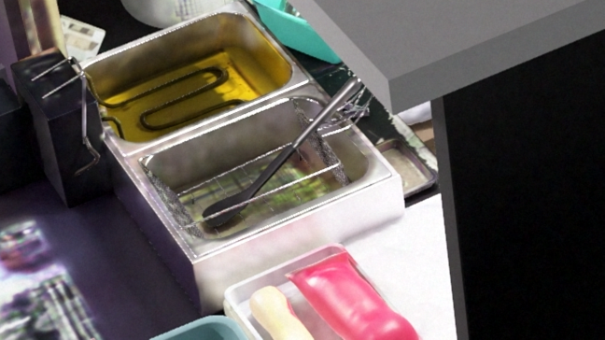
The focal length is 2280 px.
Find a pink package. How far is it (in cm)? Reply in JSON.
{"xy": [366, 309], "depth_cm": 330.2}
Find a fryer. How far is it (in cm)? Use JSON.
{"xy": [80, 147], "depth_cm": 369.6}
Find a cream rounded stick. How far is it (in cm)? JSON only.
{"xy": [277, 312], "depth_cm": 337.0}
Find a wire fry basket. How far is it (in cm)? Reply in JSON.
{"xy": [189, 228], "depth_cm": 351.1}
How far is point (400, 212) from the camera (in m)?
3.554
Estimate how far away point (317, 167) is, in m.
3.683
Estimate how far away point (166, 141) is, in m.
3.670
